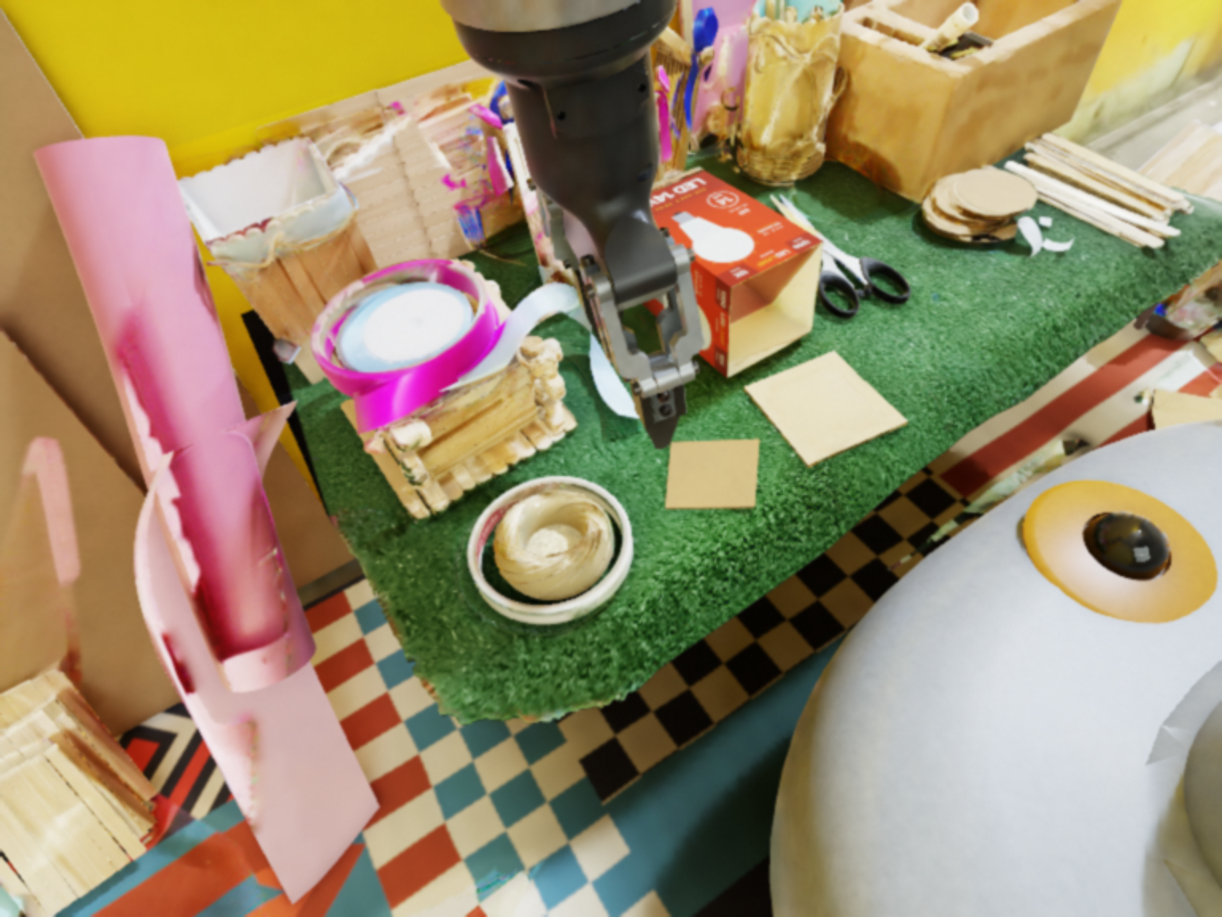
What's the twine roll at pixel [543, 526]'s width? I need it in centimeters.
6.4 cm
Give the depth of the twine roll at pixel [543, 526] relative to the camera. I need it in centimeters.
40.5 cm
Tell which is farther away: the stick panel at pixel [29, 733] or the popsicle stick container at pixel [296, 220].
The stick panel
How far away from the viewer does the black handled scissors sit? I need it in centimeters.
52.9 cm
